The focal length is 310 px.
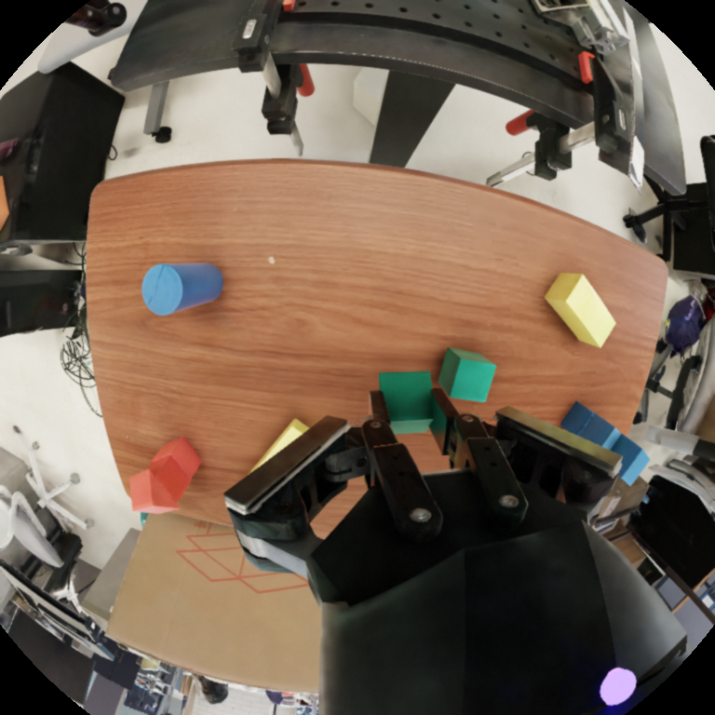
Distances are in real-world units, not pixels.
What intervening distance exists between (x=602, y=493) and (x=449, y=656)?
0.296 ft

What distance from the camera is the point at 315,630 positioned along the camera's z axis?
0.208 meters

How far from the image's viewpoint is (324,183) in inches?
7.44

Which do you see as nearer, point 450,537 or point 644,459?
point 450,537

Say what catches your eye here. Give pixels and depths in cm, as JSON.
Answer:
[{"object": "white chair", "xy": [74, 481], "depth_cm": 109.3}, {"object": "yellow block", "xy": [597, 324], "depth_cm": 19.3}, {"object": "green block", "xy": [417, 385], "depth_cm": 16.6}, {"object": "green cube", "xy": [464, 376], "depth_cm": 19.9}, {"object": "red cube", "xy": [169, 481], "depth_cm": 19.6}, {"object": "blue cylinder block", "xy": [163, 286], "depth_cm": 14.6}]

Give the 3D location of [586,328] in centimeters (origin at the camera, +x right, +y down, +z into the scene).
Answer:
(17.9, -2.3, 19.4)

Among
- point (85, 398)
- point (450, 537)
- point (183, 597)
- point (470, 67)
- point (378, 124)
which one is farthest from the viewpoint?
point (85, 398)

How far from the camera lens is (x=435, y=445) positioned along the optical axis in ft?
0.819

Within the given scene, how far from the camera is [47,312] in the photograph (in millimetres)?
717

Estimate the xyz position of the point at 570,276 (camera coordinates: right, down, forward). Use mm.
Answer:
(166, -64, 195)

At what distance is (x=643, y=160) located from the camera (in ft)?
0.505

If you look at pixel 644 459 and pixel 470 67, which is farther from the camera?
pixel 644 459

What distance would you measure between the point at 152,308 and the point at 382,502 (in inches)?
6.24

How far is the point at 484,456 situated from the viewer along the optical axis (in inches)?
3.62

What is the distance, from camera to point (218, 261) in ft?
0.660

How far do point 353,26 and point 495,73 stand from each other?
0.373 ft

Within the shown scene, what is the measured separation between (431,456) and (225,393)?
0.181m

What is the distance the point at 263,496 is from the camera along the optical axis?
79mm
